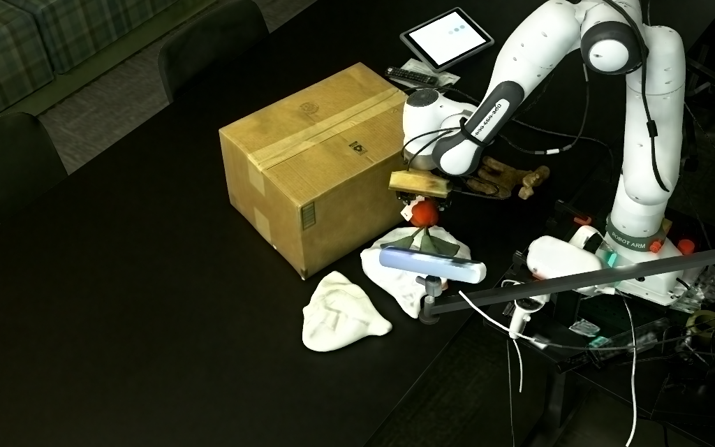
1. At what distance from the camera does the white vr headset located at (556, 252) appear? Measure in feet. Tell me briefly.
The range from the camera to the white vr headset located at (556, 252) is 5.9 ft.
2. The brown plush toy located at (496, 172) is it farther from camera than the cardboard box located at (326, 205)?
Yes.
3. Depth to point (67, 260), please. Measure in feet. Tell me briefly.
From where the picture was taken, point (67, 260) is about 7.3 ft away.
